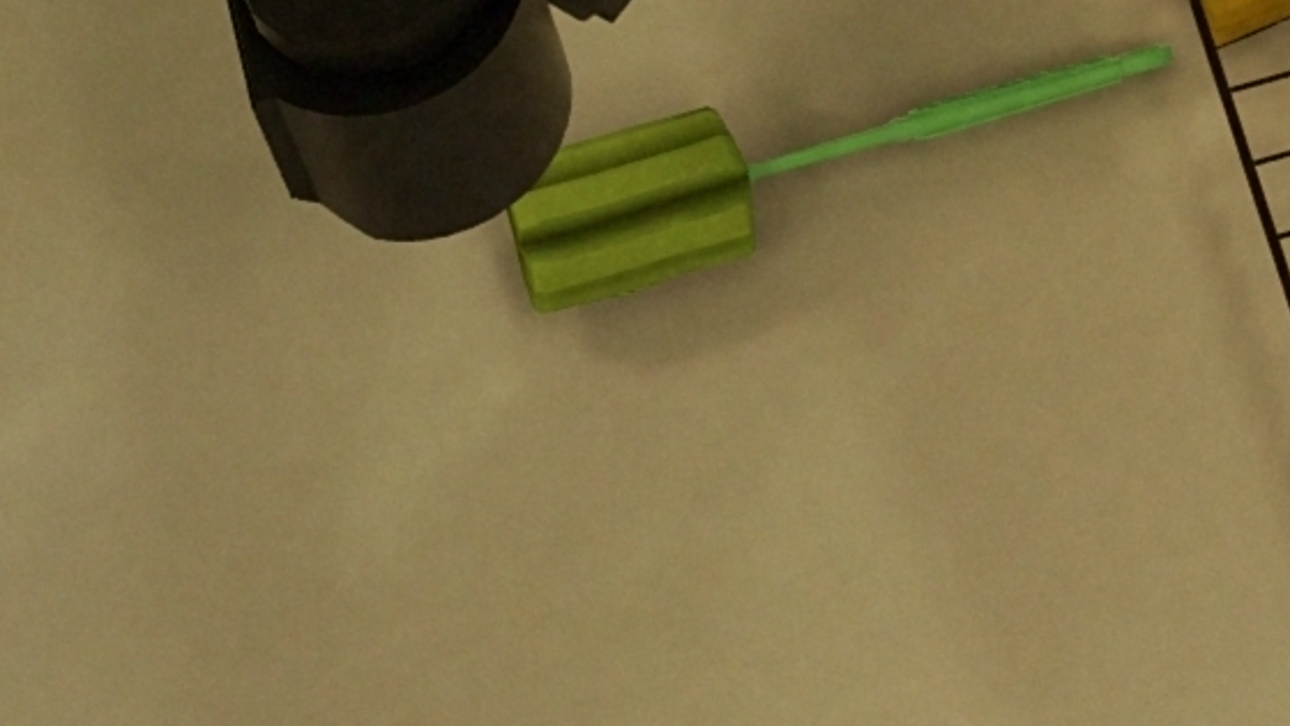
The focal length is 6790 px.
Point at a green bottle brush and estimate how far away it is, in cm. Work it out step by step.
Position in the image: (678, 180)
Edges: (515, 244), (1169, 47)
Span in pixels = √((1169 − 515)² + (244 − 47)²) = 683 px
Real span ≈ 24.6 cm
Depth = focal length × real span ÷ span in pixels = 6790 × 24.6 ÷ 683 = 244.6 cm
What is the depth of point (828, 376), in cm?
242.2
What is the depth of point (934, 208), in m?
2.442
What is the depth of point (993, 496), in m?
2.404
